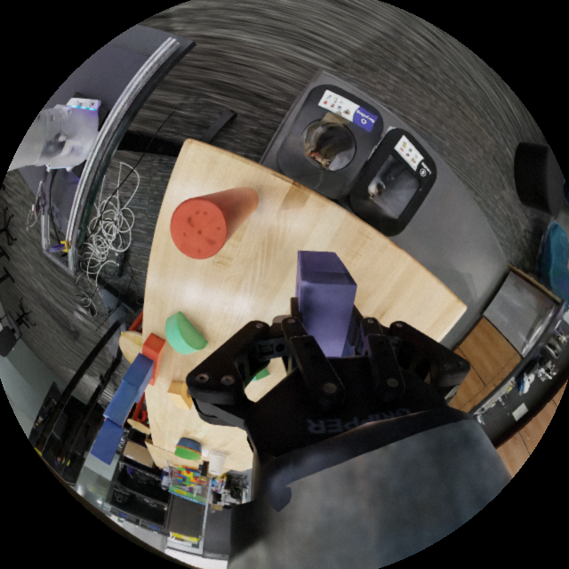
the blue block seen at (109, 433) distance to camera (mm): 176
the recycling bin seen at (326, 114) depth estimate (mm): 498
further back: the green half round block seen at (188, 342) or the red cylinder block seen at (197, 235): green half round block
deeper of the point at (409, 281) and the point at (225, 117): point at (225, 117)
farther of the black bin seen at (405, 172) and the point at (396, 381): black bin seen at (405, 172)
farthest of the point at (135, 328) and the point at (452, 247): point at (452, 247)
